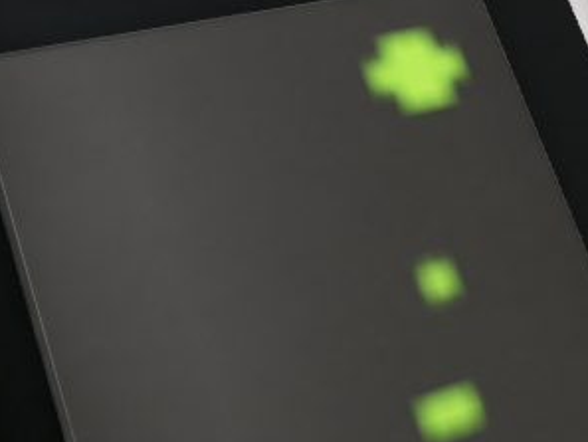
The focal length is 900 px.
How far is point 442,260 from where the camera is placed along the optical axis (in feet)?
0.855

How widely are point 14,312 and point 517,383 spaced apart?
0.137 m

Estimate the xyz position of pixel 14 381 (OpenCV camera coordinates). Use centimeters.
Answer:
(-6.9, 4.0, 23.2)

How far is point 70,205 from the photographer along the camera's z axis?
0.247 meters

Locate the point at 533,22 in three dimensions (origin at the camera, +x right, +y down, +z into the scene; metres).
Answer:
(0.081, -0.066, 0.299)

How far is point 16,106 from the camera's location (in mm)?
254

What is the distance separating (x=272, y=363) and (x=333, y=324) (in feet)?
0.067

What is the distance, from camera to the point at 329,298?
0.251 meters

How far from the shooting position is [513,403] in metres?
0.249

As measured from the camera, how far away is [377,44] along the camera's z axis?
282 millimetres

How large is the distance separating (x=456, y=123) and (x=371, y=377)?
85 millimetres

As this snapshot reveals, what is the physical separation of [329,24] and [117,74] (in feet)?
0.216

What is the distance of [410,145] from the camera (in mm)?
272

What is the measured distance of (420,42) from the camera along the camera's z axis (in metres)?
0.285

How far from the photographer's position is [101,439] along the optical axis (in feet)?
0.747

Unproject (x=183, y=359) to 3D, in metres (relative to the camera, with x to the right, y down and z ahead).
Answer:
(-0.028, 0.036, 0.238)

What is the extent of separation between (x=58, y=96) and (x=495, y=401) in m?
0.148
